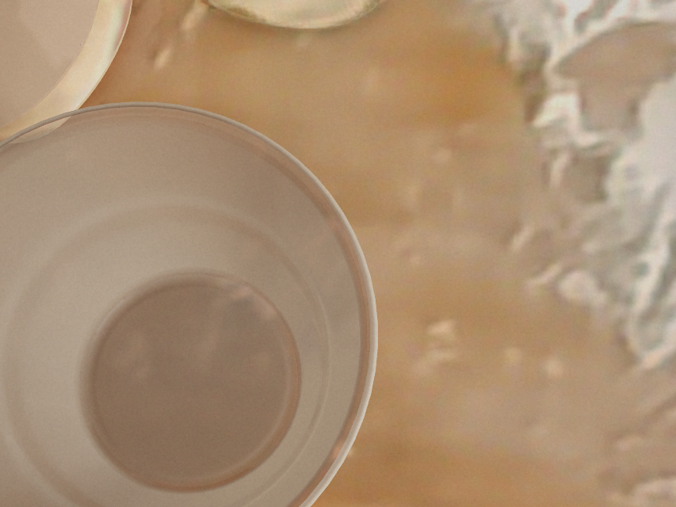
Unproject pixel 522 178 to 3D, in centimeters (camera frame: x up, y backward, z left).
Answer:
(1.8, -22.8, -4.5)

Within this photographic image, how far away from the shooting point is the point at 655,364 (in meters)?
0.218

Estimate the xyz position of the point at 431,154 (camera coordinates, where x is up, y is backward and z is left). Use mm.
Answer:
(24, -229, -23)

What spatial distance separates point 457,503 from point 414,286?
0.050 metres

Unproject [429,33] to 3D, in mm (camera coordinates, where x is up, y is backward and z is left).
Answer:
(55, -236, -23)

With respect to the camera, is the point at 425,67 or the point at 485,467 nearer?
the point at 485,467

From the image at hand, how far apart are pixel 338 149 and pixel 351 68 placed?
21mm

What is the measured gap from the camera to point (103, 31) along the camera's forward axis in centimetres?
23.0

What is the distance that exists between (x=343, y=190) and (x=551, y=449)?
0.077 meters

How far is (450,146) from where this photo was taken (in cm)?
22.9

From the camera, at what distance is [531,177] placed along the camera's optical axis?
0.748ft

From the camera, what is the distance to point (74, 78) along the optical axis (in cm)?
22.7

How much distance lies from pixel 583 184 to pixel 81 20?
0.418 ft

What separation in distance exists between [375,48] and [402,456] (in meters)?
0.099

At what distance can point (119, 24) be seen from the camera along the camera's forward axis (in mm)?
232

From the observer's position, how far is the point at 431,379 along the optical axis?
0.710 feet

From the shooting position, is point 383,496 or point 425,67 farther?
point 425,67

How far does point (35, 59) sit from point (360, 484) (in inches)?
4.92

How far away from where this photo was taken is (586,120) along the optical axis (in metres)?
0.232

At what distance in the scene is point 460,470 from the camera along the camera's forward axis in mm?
212
